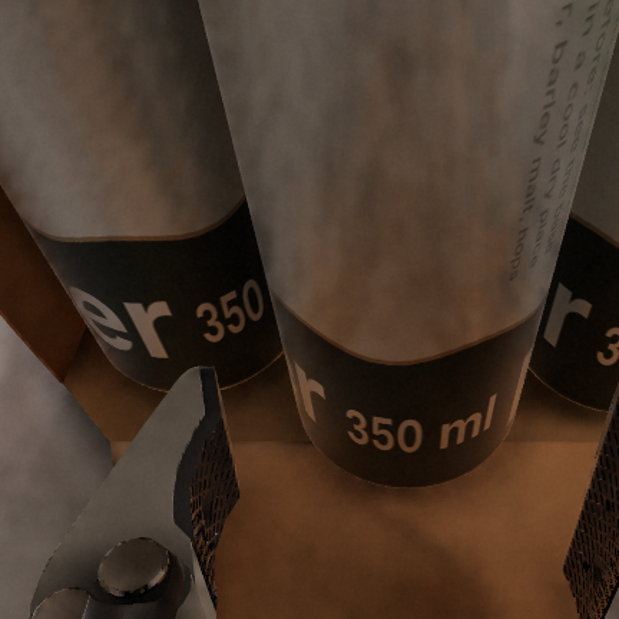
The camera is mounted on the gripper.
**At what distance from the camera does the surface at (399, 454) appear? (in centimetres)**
Its depth is about 14.6 centimetres.

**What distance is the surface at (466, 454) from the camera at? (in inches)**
That's 5.9 inches.

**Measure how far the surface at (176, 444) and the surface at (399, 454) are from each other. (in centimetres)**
Close to 5.6 centimetres.

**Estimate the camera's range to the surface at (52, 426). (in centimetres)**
The surface at (52, 426) sits about 19.7 centimetres away.

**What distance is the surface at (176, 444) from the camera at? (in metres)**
The camera is 0.108 metres from the surface at (176, 444).

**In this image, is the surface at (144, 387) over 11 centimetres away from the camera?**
yes

